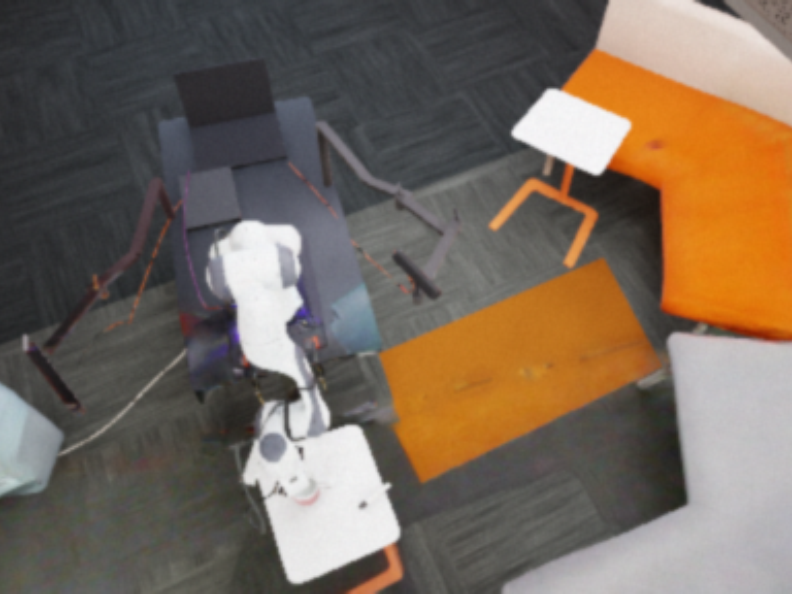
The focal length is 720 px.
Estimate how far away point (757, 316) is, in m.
2.793
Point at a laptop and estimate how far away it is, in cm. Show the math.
Position in the image: (229, 128)
Opposite edges: (218, 64), (242, 166)
Size in pixels = √((242 − 218)² + (166 − 64)²) = 105 px
True size ≈ 38.6 cm
Distance from the camera = focal length × true size ÷ size in pixels = 720 × 38.6 ÷ 105 = 264.7 cm
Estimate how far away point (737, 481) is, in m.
2.444
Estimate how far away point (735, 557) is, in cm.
231.7
